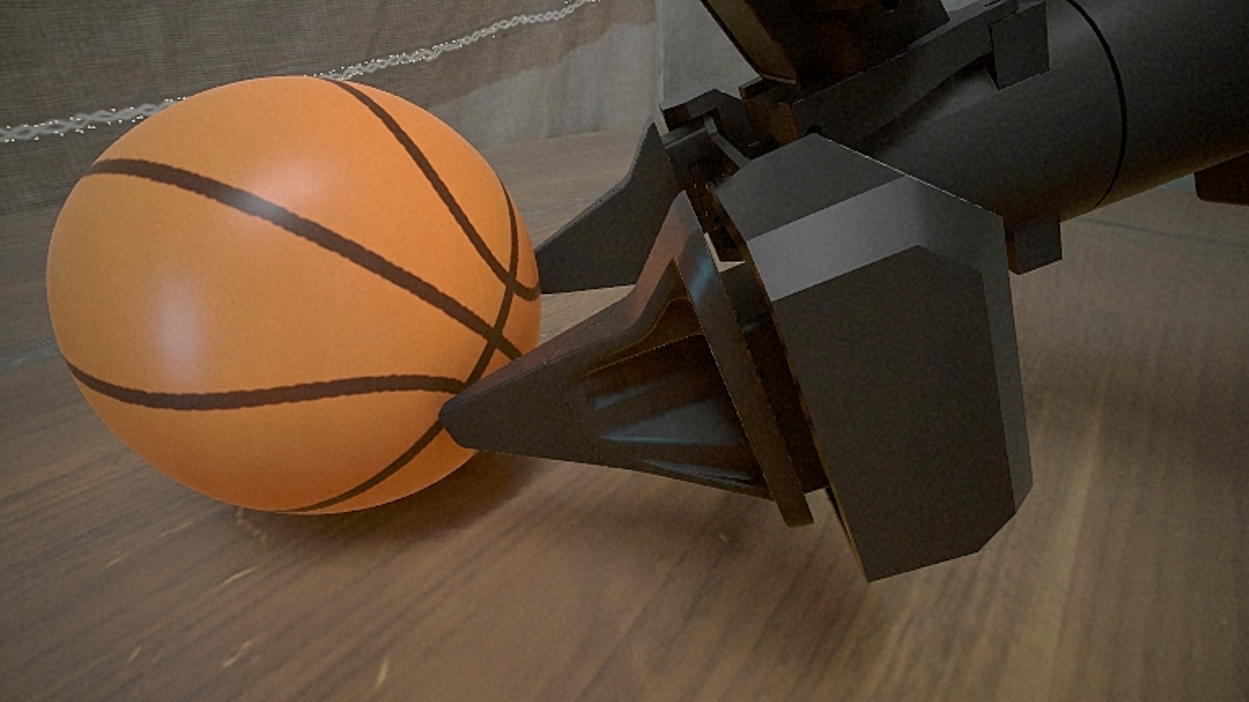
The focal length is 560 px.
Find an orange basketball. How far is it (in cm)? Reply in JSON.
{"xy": [265, 316], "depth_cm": 10.4}
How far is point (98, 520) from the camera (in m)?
0.163
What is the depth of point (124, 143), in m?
0.114
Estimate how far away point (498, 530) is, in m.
0.164
